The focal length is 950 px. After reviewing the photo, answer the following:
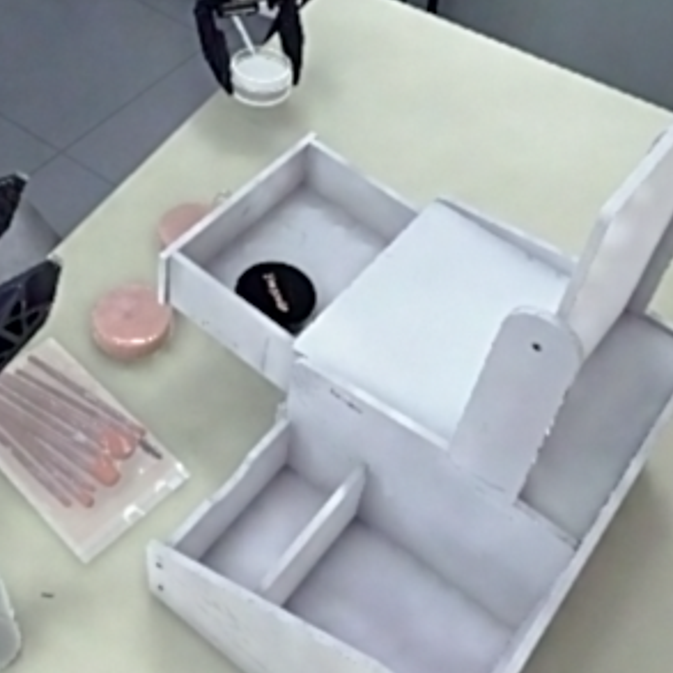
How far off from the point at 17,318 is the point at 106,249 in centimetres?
29.9

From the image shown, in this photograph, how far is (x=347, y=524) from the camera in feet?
1.95

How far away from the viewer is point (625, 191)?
351 mm

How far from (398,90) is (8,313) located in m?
0.53

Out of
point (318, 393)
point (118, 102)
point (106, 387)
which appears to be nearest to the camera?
point (318, 393)

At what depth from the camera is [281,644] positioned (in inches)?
18.68

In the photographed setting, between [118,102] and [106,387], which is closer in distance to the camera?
[106,387]

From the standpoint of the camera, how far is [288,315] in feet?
1.92

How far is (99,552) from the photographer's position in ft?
1.88

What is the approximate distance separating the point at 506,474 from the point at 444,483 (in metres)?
0.05

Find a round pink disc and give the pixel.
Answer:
(129, 318)

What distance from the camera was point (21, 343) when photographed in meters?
0.42

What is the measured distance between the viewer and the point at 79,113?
190.9 cm

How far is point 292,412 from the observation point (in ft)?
1.85

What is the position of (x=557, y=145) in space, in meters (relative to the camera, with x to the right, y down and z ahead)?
(0.192, -0.168, 0.836)

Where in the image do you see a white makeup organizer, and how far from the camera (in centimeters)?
(398, 515), 56.5 centimeters

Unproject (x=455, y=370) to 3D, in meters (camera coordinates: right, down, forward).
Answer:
(0.065, 0.018, 0.536)

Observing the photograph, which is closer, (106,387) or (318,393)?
(318,393)

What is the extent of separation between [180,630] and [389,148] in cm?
43.7
